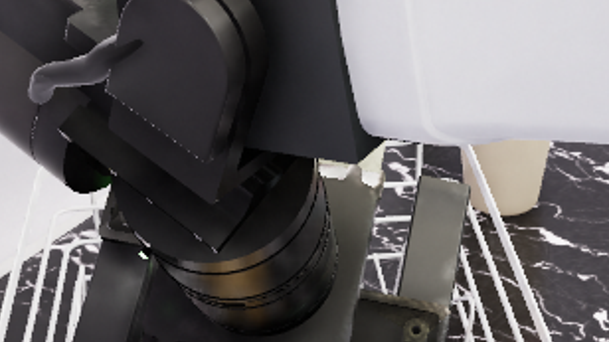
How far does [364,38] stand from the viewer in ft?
0.74

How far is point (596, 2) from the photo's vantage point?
0.20 metres

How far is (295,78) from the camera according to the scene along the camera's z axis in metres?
0.24

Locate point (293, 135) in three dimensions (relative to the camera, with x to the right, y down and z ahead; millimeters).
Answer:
(-2, -8, 249)

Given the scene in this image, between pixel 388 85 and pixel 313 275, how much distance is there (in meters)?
0.13

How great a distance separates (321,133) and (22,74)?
111 millimetres

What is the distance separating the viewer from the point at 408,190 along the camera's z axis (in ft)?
3.09

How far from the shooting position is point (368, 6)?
22.3 centimetres

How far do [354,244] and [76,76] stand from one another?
0.15m

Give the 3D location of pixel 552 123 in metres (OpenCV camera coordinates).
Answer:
(0.050, -0.010, 0.219)

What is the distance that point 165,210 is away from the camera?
0.29 m

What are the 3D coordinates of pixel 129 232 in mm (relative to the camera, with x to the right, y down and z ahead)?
(-68, 24, 427)

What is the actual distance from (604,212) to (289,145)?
0.70 meters

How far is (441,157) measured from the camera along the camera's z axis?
98.7cm

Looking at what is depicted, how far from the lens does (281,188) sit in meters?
0.30

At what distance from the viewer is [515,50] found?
8.42 inches
